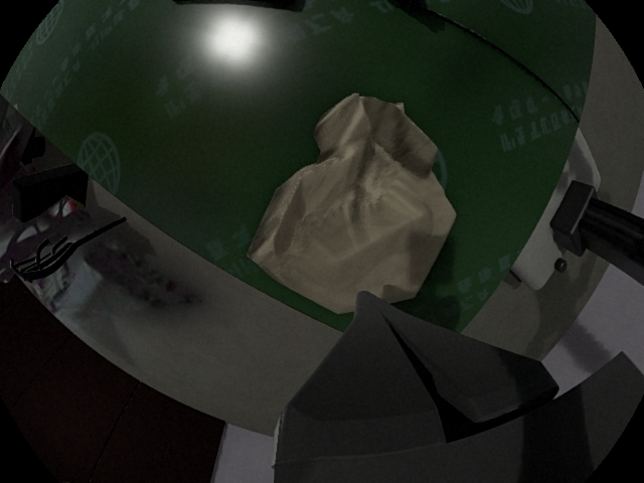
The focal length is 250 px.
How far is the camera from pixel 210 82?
157 millimetres

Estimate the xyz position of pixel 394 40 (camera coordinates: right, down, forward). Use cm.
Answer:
(5.9, -16.2, 14.6)

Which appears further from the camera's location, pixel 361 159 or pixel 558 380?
pixel 558 380

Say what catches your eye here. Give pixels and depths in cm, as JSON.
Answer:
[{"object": "beige cloth", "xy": [394, 220], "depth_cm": 18.2}]

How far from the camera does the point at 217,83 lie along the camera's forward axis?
158 millimetres

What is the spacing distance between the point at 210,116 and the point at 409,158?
0.528 ft

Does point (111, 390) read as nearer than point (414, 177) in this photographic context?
No

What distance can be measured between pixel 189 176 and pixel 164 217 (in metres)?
0.05

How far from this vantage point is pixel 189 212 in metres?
0.20

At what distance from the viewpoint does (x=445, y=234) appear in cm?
19.8

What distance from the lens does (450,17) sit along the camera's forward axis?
0.432 ft

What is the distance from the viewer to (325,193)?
0.581 ft

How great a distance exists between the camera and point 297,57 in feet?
0.50

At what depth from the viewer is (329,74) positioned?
15.9cm

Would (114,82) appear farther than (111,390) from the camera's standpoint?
No

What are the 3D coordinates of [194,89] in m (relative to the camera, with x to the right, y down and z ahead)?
(-0.106, -0.127, 0.158)

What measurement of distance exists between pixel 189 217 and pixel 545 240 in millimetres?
767

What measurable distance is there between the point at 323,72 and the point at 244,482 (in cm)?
157.3
